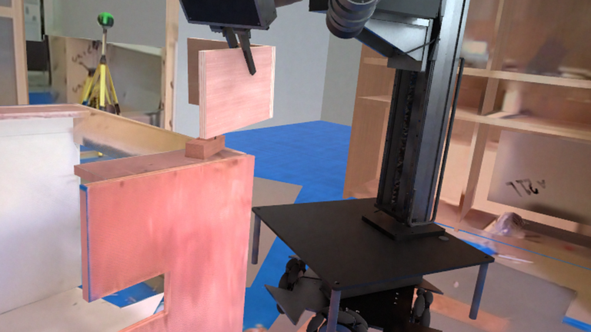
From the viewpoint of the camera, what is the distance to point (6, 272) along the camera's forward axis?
1.283 metres

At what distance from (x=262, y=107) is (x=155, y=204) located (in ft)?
0.938

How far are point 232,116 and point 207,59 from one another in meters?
0.125

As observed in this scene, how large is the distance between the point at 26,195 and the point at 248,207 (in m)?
0.748

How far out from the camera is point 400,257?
113.3 centimetres

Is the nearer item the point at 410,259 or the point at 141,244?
the point at 141,244

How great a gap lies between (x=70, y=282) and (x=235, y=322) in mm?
754

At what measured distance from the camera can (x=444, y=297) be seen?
64.25 inches

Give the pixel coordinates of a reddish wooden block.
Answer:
[207,145]

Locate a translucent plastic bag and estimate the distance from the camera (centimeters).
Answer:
(509, 222), 222.3 centimeters

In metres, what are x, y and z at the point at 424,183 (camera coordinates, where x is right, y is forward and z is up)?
(0.367, 1.281, -0.049)

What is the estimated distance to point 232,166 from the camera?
2.865 ft

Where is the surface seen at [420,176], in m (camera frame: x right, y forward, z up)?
(0.341, 1.226, -0.028)

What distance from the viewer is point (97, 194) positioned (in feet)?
2.160

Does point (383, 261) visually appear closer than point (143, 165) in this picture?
No

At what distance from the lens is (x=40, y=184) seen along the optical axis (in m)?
1.303

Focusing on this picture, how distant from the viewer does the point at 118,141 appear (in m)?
1.196

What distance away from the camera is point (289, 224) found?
4.199 ft

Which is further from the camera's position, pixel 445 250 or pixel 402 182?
pixel 402 182
